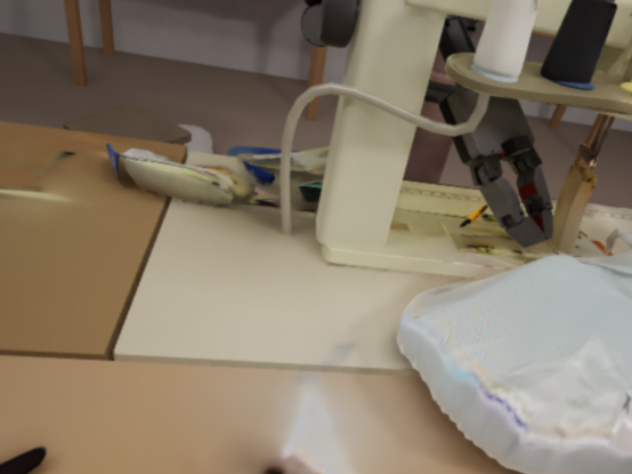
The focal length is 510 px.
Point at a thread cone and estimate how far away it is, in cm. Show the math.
Position in the image: (517, 2)
Opposite edges: (487, 19), (531, 33)
Apparent size = sqrt((531 - 487)^2 + (33 - 19)^2) = 46 px
Physical size ≈ 5.0 cm
Distance from the camera = focal length * physical size / apparent size = 510 * 5.0 / 46 = 55.4 cm
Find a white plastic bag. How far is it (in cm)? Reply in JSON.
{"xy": [610, 337], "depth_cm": 55.5}
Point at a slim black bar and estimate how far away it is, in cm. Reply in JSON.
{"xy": [15, 465], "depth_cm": 44.0}
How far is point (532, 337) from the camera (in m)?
0.559
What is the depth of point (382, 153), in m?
0.702
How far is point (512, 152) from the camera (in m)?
0.768
